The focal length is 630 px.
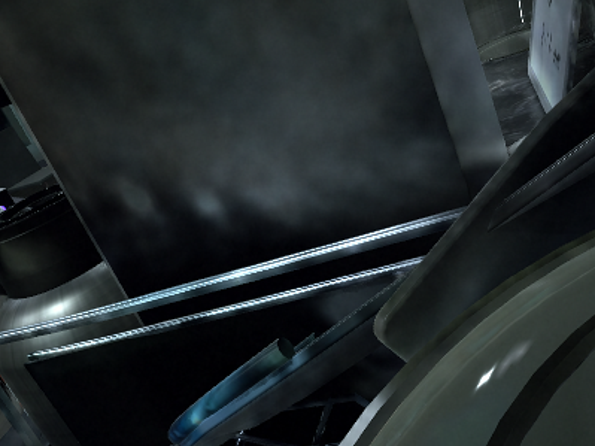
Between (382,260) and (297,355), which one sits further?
(382,260)

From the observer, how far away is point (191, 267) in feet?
0.951

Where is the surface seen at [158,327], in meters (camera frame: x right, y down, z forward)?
(-0.057, 0.043, 0.261)

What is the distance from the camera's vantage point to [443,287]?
0.109 metres

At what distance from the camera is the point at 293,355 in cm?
13.4

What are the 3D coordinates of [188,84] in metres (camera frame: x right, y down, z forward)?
(-0.043, -0.055, 0.245)

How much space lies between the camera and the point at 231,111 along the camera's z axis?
0.246 meters

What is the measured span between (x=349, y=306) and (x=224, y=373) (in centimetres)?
6.6

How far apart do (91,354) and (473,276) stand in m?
0.209

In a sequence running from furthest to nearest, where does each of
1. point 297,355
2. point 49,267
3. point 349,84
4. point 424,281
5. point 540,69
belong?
point 540,69, point 49,267, point 349,84, point 297,355, point 424,281

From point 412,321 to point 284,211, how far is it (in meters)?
0.157

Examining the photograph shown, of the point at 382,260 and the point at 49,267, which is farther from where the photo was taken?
the point at 49,267

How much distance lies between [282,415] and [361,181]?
10.6cm

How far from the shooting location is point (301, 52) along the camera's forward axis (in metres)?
0.227

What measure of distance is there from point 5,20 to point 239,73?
102mm

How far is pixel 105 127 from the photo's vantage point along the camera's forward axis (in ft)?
0.870

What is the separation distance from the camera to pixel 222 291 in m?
0.292

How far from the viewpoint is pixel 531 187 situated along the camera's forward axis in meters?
0.105

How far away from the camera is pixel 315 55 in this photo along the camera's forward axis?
0.226 meters

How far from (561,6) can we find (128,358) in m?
0.568

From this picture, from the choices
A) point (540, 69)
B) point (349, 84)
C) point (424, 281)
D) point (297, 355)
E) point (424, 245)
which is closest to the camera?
point (424, 281)

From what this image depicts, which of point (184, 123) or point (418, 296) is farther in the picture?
point (184, 123)

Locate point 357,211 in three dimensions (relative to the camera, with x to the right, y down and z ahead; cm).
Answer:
(2.4, -0.5, 25.2)
